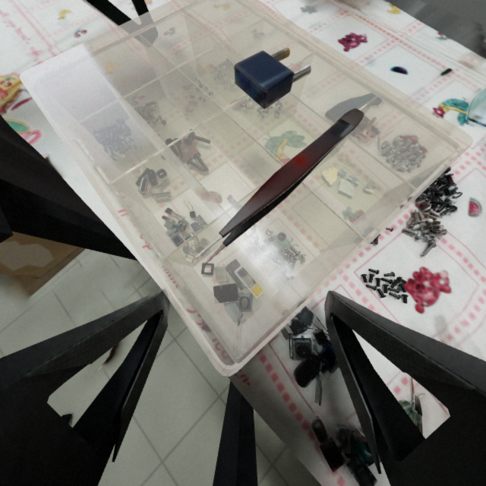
Query: how far is the surface at column 42, row 225 off the gripper centerline, left or right? Measure in inches. No need to be exact. Just the number. Positive means right.
Result: -12
Query: The surface at column 473, row 117, relative to the gripper: left side or right side?
Result: right
Query: In the wrist-mounted camera's picture, how far above or below the tool's aim does the surface at column 473, row 117 appear? Measure in inches. No need to be exact. Just the number. Count down as positive.
Result: -5
Query: Do you need to move left to be aligned with the surface at column 71, row 216? (yes/no)
Result: yes
Query: Along the approach direction, how far must the gripper still advance to reach the surface at column 71, row 216? Measure in inches. No need to be exact. Just the number.
Result: 7
